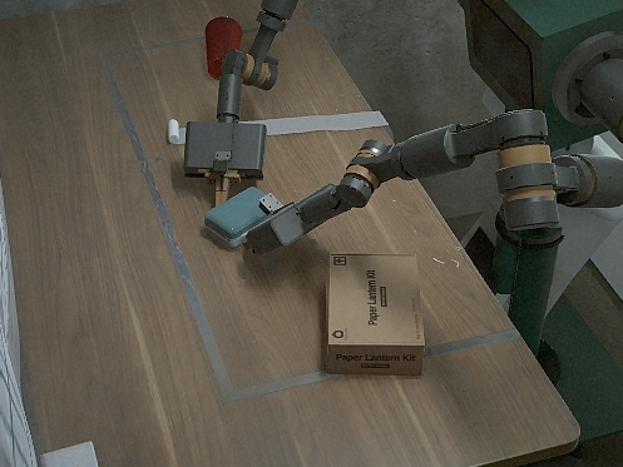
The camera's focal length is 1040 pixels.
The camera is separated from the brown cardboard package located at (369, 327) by 154 centimeters.
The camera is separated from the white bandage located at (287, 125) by 205 centimeters.
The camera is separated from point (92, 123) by 206 centimeters.
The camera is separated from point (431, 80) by 287 centimeters.
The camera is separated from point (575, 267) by 221 centimeters.
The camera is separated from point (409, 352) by 152 centimeters.
